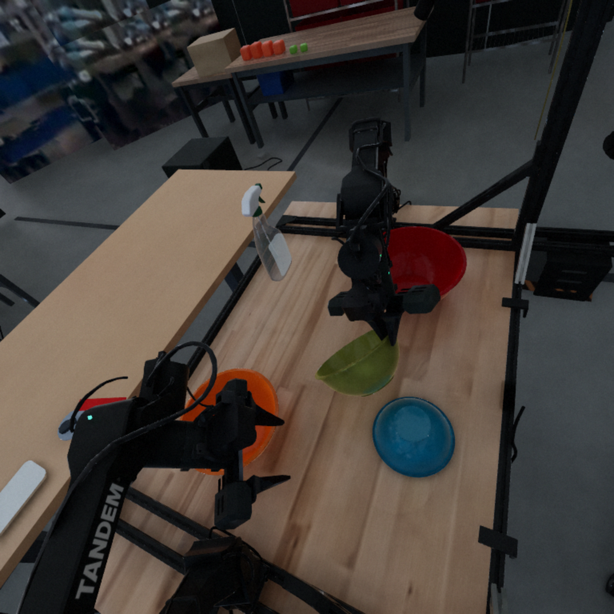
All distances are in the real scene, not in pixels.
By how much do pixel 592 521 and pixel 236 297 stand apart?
145.8 centimetres

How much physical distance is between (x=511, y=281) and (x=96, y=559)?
0.92m

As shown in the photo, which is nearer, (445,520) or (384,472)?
(445,520)

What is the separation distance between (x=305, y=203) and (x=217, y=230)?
342mm

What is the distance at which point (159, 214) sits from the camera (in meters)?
1.40

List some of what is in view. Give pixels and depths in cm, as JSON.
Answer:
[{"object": "blue bowl", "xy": [402, 436], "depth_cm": 60.7}, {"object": "flat white slab", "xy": [29, 476], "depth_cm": 74.9}, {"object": "clear spray bottle", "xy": [276, 245], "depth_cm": 95.4}, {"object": "green bowl", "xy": [362, 376], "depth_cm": 57.4}]

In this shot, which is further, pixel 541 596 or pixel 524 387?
pixel 524 387

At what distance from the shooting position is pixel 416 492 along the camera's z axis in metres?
0.60

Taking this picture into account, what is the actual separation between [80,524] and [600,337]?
200.7 cm

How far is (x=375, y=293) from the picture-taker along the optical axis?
1.581 ft

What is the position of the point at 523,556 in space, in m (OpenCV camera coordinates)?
(0.754, 0.868, 1.156)

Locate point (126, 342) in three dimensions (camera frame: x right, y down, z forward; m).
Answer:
(-0.525, 0.104, 0.967)

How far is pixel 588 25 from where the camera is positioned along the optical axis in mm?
518

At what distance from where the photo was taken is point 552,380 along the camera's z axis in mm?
1482

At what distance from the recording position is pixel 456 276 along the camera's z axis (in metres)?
0.79

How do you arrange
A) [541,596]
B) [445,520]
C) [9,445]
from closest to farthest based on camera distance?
[445,520] < [9,445] < [541,596]

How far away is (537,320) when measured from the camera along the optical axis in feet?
5.48

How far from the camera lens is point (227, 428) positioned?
40.3 centimetres
